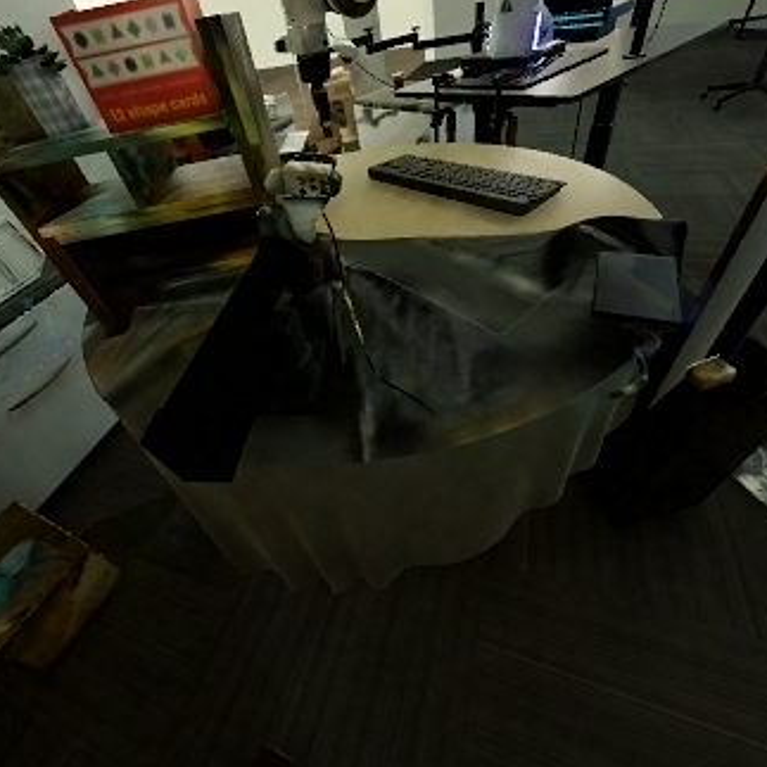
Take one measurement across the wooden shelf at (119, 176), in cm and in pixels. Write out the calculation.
Actual size ≈ 33.3 cm
Endpoints: (10, 207), (272, 134)
Size in the image = sqrt((272 - 10)^2 + (207 - 134)^2) = 272 px
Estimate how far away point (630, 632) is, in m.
0.821
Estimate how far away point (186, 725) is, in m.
0.822
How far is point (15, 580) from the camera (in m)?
0.949
